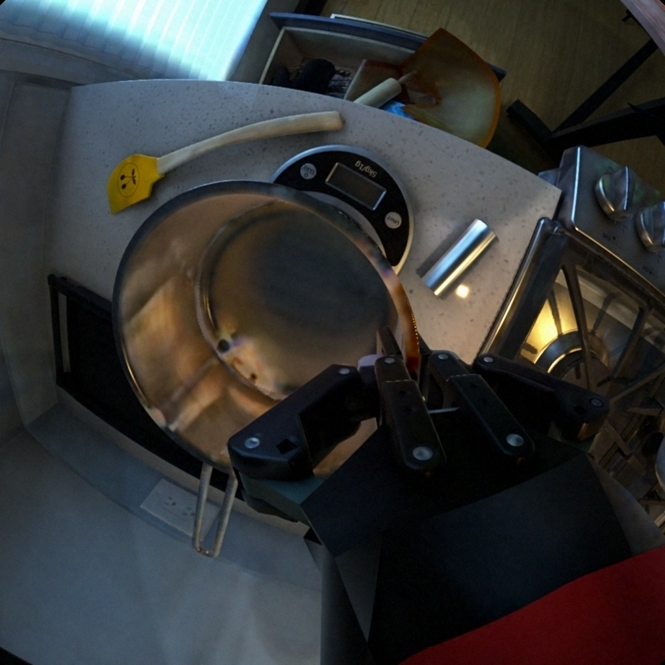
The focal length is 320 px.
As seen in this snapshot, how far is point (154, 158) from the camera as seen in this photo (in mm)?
297

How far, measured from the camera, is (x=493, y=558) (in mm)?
31

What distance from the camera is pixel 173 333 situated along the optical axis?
217mm

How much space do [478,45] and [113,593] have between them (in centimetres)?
182.0

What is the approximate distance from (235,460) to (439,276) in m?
0.248

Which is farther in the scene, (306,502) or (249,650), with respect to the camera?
(249,650)

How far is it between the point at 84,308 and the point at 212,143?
321mm

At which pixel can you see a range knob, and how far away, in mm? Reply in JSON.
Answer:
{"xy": [623, 188], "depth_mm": 197}

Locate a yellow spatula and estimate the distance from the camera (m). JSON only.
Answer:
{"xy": [120, 186], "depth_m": 0.323}

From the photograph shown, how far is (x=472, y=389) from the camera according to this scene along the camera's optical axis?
0.094m

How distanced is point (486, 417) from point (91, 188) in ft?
1.689

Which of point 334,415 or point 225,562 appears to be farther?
point 225,562

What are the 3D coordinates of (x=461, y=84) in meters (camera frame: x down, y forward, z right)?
(-0.722, 0.689, 0.376)

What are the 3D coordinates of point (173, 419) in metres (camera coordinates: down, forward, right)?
(0.058, 0.189, -0.105)

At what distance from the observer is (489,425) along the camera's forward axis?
0.252ft

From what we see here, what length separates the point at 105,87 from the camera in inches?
10.92

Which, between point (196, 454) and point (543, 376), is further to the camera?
point (196, 454)

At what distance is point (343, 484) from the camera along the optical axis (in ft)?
0.239

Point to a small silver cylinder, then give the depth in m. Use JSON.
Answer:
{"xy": [446, 280], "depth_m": 0.277}

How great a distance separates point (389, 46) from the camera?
639 mm

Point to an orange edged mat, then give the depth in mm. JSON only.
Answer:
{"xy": [446, 52], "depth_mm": 577}
